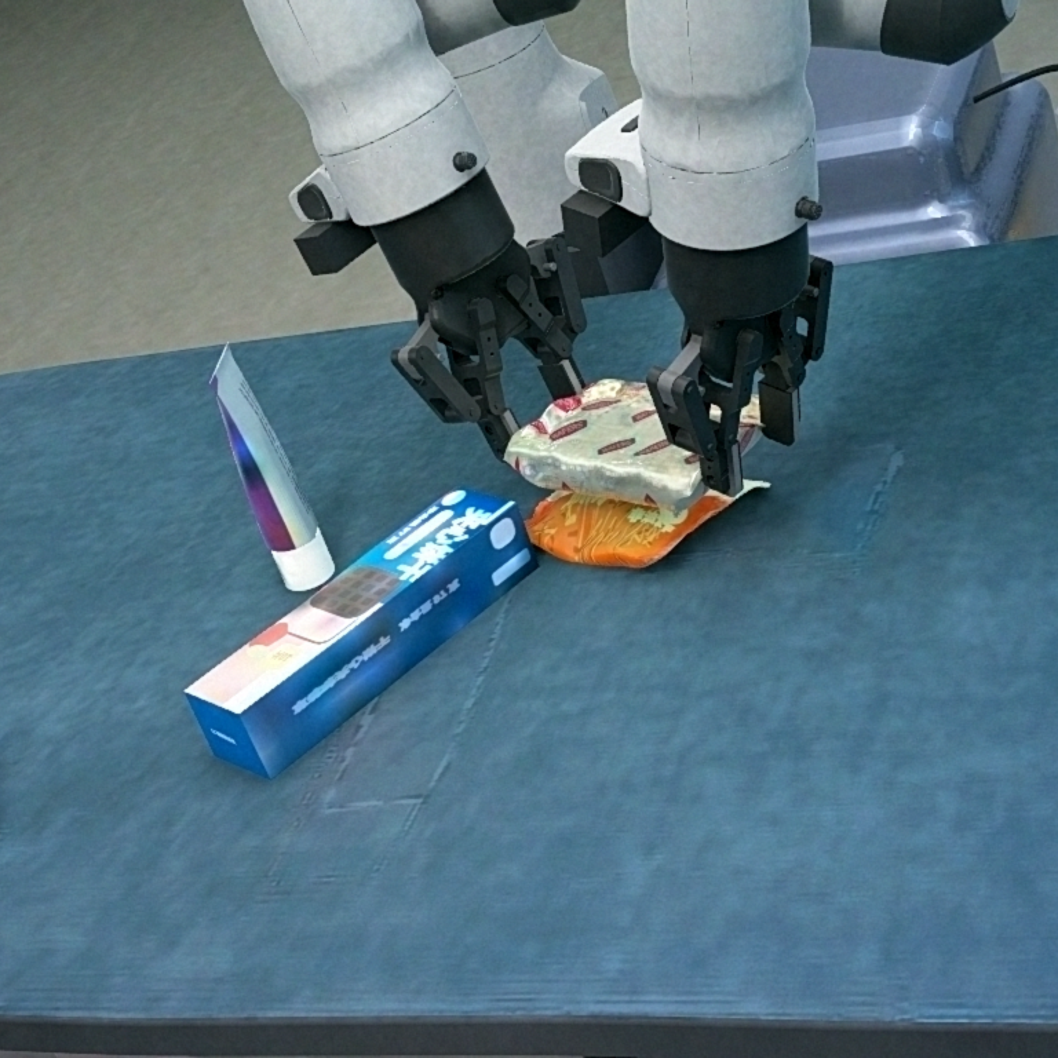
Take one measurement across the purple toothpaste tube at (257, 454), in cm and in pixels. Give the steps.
Real size ≈ 12.6 cm
Edges: (218, 362), (298, 548)
Apparent size = √((298 − 218)² + (548 − 362)²) = 202 px
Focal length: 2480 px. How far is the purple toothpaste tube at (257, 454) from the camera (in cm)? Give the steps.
Distance = focal length × real size ÷ apparent size = 2480 × 12.6 ÷ 202 = 154.7 cm
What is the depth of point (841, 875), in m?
1.149
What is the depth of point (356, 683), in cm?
139.3
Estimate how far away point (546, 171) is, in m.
1.836
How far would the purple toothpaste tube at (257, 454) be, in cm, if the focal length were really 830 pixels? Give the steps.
Distance = focal length × real size ÷ apparent size = 830 × 12.6 ÷ 202 = 51.8 cm
